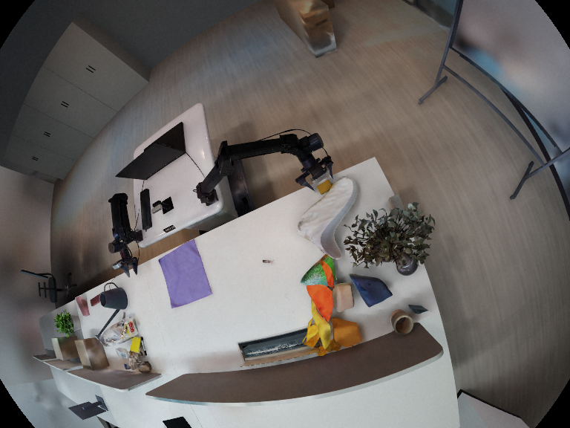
(1) Estimate how far the potted plant at pixel [384, 249] lies from the white curved slab at pixel [338, 203] in the physical scene. Tell me briefly.
Solution: Around 0.286 metres.
(2) Estimate how far the whiteboard at pixel [468, 36] lies from the purple cloth at pixel [182, 261] in the physical scene. Tell me briefly.
Solution: Around 2.262 metres.
(3) Estimate how far the point at [300, 302] lies from the point at [496, 174] in the physical scene. Tell me briefly.
Solution: Around 1.872 metres.
(4) Estimate how far the point at [156, 383] lies from the point at [186, 159] in the physical scene. Tell me briefly.
Solution: Around 1.472 metres.
